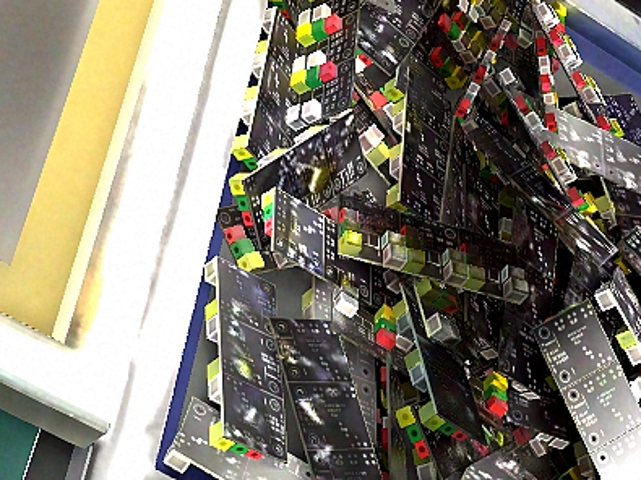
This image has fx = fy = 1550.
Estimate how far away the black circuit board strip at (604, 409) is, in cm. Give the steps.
Physical size ~ 3.6 cm
Endpoints: (587, 376), (618, 437)
Size in the image = sqrt((618 - 587)**2 + (437 - 376)**2) = 68 px
Depth = focal length * physical size / size in the image = 1550 * 3.6 / 68 = 82.1 cm
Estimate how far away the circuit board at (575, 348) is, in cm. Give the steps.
Physical size ~ 3.6 cm
Endpoints: (557, 313), (588, 374)
Size in the image = sqrt((588 - 557)**2 + (374 - 313)**2) = 68 px
Depth = focal length * physical size / size in the image = 1550 * 3.6 / 68 = 82.1 cm
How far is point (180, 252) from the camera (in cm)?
75.1
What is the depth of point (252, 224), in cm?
79.7
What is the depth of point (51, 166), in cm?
73.6
